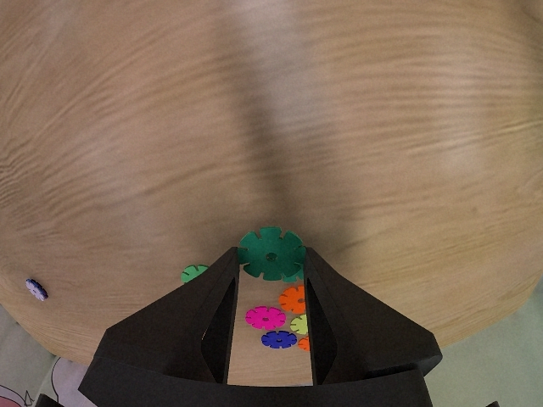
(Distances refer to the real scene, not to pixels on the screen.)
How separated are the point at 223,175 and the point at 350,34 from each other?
9.5cm

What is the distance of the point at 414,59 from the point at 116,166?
6.78 inches

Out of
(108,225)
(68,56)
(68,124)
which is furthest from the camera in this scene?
(108,225)

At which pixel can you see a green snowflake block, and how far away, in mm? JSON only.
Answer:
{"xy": [290, 255], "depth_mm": 113}

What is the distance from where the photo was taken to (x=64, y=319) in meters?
0.231

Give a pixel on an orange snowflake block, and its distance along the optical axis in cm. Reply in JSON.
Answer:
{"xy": [291, 300], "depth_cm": 17.0}

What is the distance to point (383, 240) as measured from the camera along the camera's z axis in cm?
14.6

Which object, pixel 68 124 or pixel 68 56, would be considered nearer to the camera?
pixel 68 56

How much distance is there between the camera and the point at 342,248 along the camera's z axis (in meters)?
0.149

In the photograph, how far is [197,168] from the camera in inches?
4.91

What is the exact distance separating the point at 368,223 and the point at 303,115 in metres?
0.074

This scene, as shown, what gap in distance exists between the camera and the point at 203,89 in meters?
0.105

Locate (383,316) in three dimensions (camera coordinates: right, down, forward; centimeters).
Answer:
(2.8, 2.8, 5.2)

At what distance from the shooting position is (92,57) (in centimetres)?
9.2

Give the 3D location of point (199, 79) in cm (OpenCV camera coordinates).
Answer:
(-3.4, -5.8, 10.2)

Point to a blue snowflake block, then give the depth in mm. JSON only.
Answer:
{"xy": [273, 337], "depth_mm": 197}

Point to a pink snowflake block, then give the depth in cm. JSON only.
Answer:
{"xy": [256, 315], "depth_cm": 18.1}

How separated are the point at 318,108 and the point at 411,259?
12.4 centimetres

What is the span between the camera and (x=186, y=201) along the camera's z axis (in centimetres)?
13.5

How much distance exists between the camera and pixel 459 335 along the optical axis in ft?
0.740

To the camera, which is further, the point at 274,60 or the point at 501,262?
the point at 501,262
